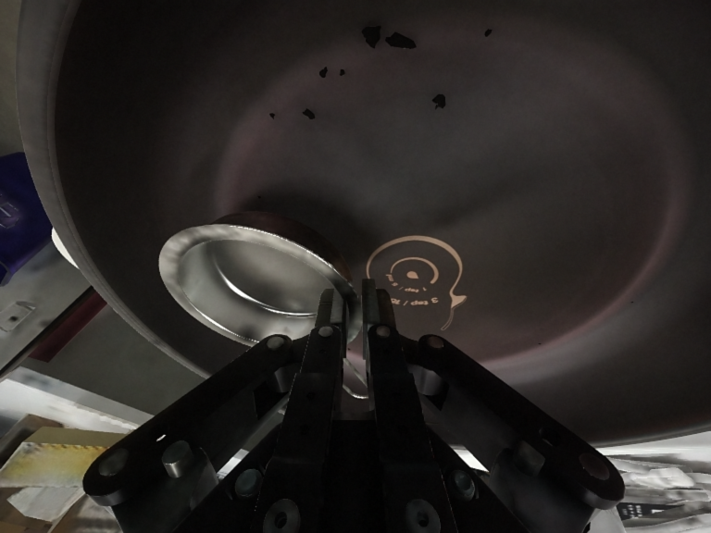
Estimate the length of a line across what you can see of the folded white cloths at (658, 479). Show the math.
Physical span ≈ 4.6 cm
Opposite edges: (656, 500), (660, 463)
Span in the image = √((660 - 656)² + (500 - 463)²) = 37 px
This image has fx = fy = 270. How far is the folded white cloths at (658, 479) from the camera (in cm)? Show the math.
Distance from the camera = focal length · physical span / span in the image = 270 · 4.6 / 37 = 33.6 cm
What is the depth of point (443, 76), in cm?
9.6
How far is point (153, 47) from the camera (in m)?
0.077
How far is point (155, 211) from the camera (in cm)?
13.4
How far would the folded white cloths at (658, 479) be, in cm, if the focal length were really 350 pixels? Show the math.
Distance from the camera = focal length · physical span / span in the image = 350 · 4.6 / 37 = 43.5 cm
